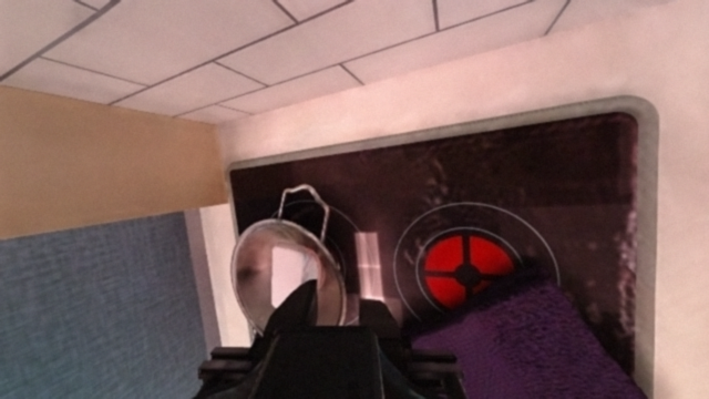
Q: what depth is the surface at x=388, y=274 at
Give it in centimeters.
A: 16.1 centimeters
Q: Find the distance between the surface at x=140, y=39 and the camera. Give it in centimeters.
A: 8.8 centimeters
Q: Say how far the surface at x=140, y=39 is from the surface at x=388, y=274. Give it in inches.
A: 6.8 inches
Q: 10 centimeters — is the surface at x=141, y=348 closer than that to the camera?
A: no
